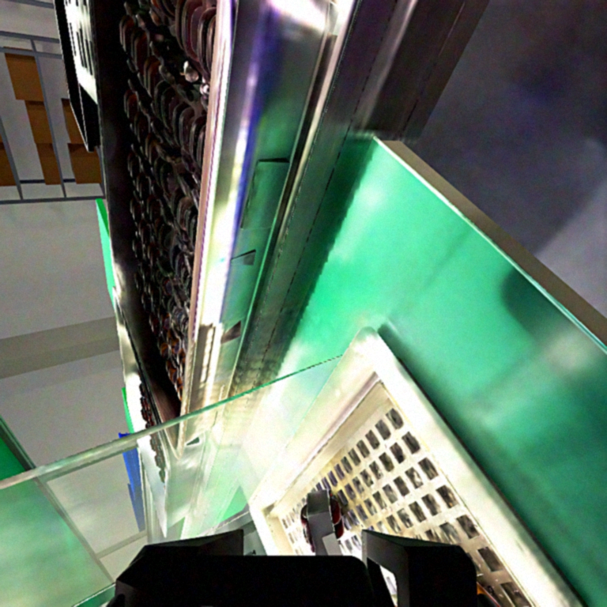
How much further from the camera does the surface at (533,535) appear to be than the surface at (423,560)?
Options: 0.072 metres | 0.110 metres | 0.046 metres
0.072 metres
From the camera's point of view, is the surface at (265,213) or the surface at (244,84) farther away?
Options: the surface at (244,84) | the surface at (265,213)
the surface at (265,213)
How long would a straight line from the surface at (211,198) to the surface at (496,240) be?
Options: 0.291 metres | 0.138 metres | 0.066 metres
0.138 metres
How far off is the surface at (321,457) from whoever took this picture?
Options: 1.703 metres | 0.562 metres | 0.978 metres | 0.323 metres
0.323 metres
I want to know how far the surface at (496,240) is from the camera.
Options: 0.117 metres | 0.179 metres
0.179 metres
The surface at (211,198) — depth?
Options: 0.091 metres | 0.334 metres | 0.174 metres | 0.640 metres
0.174 metres
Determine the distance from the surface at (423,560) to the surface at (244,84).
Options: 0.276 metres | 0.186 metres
0.186 metres
